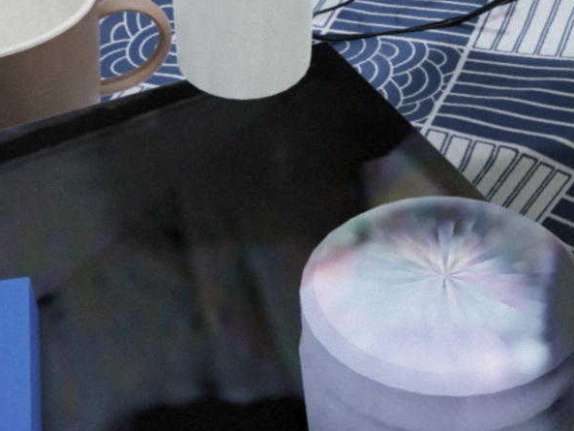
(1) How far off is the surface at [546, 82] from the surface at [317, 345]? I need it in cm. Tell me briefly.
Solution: Straight line: 31.0 centimetres.
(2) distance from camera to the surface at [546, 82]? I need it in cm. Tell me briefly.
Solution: It's 48.3 centimetres away.
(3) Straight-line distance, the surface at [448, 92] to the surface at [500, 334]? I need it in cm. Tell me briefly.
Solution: approx 29.8 centimetres
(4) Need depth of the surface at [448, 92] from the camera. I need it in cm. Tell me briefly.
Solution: The surface at [448, 92] sits about 48.6 centimetres away.
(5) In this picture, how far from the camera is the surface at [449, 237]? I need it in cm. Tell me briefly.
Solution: Estimated at 22.4 centimetres.
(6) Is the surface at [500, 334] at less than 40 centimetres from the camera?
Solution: Yes
